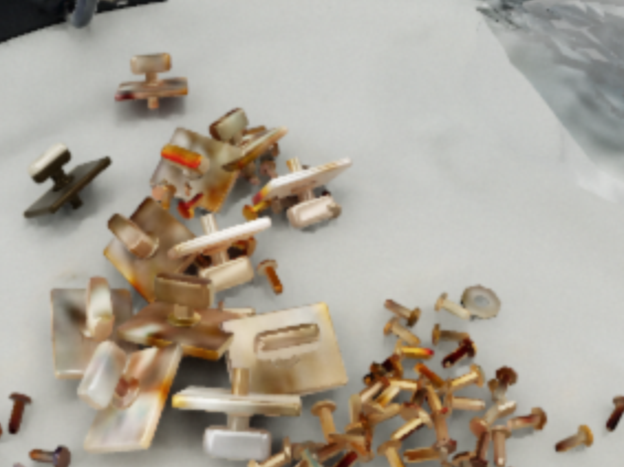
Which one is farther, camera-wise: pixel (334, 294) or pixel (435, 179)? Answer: pixel (435, 179)
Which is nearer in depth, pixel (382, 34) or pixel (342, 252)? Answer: pixel (342, 252)
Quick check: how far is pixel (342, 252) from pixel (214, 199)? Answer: about 3.9 cm
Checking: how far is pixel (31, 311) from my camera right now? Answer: about 14.1 cm
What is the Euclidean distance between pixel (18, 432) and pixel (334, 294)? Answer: about 8.4 cm
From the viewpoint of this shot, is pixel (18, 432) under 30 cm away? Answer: yes
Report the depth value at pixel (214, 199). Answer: about 16.8 cm
